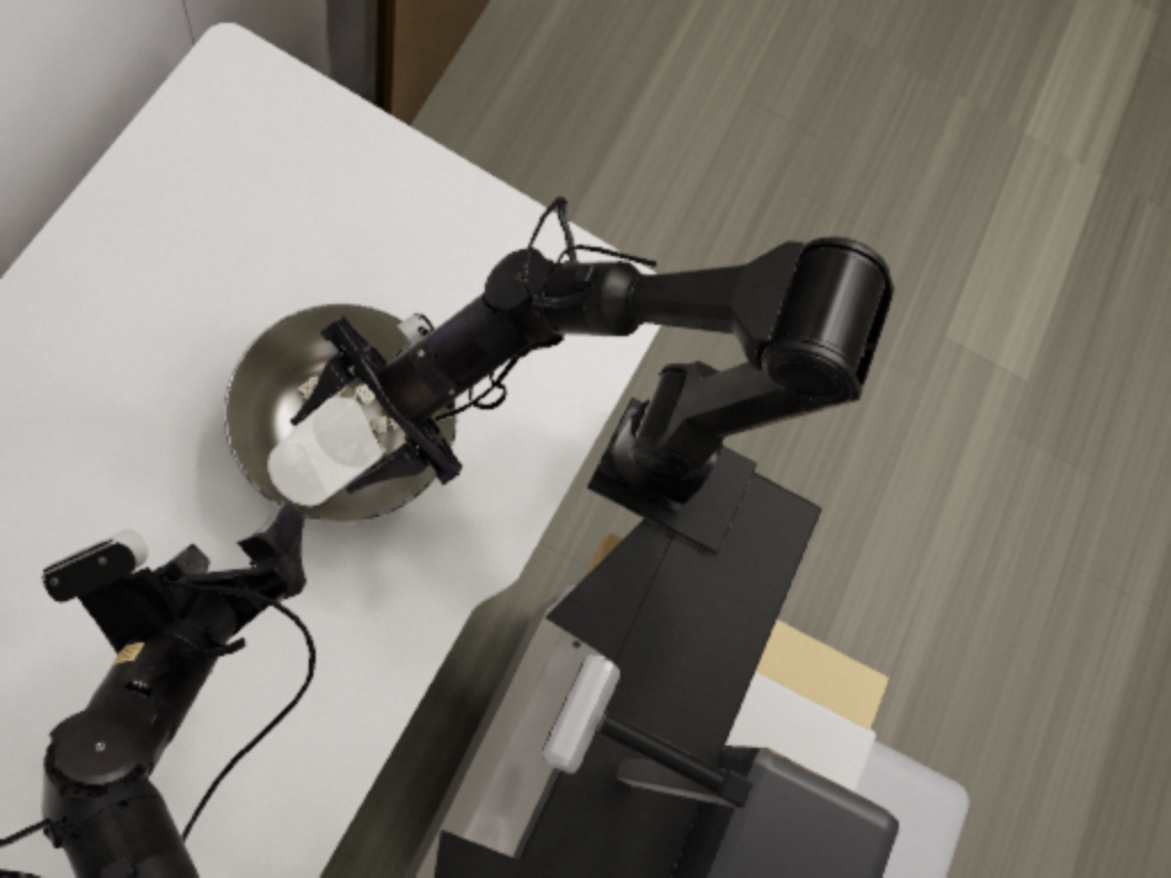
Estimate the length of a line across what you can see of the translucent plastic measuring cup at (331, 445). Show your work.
True size ≈ 9.5 cm
Endpoints: (277, 486), (365, 420)
Size in the image = √((365 - 277)² + (486 - 420)²) = 110 px
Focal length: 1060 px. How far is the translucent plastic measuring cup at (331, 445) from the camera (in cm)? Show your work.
Distance = focal length · true size / size in the image = 1060 · 9.5 / 110 = 91.5 cm
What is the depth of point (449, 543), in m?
1.089
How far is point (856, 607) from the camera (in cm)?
194.6
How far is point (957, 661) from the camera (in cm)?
195.6
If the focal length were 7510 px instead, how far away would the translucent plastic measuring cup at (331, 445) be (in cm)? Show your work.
Distance = focal length · true size / size in the image = 7510 · 9.5 / 110 = 648.6 cm
